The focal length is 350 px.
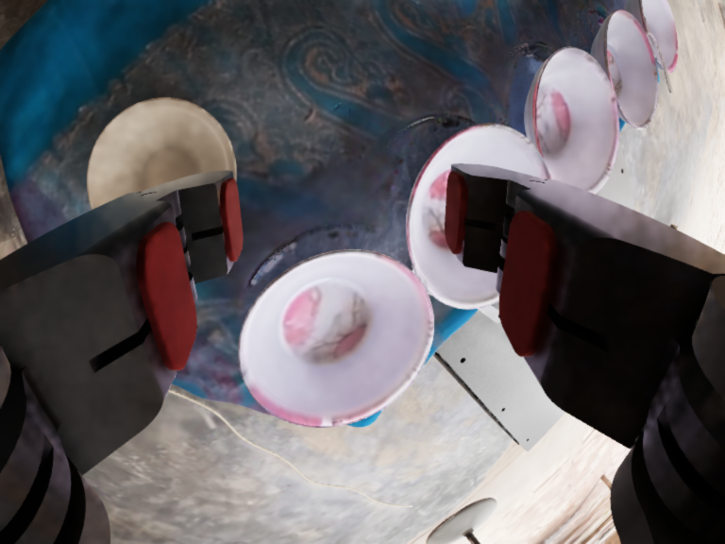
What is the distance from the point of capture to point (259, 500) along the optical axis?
0.997 metres

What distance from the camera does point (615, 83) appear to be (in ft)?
1.132

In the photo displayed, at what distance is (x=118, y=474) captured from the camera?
773mm

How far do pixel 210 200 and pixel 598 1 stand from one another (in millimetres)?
541

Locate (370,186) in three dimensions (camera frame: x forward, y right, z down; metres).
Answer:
(0.282, 0.007, -0.070)

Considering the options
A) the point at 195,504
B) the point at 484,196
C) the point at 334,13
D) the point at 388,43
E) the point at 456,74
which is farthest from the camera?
the point at 195,504

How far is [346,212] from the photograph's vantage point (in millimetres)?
282

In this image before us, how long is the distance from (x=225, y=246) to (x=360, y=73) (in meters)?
0.195

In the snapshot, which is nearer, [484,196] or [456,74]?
[484,196]

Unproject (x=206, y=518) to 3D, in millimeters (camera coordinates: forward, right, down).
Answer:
(947, -558, 878)

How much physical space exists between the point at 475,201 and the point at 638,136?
5.435ft

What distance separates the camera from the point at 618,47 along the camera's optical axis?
31.9 centimetres

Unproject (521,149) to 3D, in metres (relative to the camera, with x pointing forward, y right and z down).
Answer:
(0.272, 0.139, -0.107)

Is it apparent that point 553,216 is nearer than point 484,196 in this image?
Yes

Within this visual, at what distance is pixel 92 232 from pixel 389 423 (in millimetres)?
1144

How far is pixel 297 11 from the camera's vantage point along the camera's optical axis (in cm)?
21.4

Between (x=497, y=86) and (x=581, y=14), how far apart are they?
0.208 meters

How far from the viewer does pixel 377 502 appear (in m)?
1.229

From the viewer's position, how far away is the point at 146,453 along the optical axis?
2.593ft

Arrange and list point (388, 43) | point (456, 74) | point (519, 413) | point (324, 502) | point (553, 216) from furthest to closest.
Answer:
point (324, 502)
point (519, 413)
point (456, 74)
point (388, 43)
point (553, 216)

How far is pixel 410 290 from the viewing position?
0.281 m

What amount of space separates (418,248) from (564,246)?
0.223 metres
